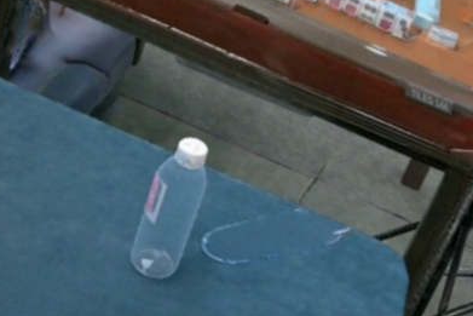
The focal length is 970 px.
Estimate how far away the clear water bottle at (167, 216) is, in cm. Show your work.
True size ≈ 5.4 cm
Endpoints: (144, 209), (192, 225)
Size in pixels = sqrt((192 - 144)^2 + (225 - 209)^2) = 51 px
Distance = focal length * true size / size in pixels = 970 * 5.4 / 51 = 102.7 cm
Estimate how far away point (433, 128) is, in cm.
167.9
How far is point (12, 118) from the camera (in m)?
1.21
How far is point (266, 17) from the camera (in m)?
1.67
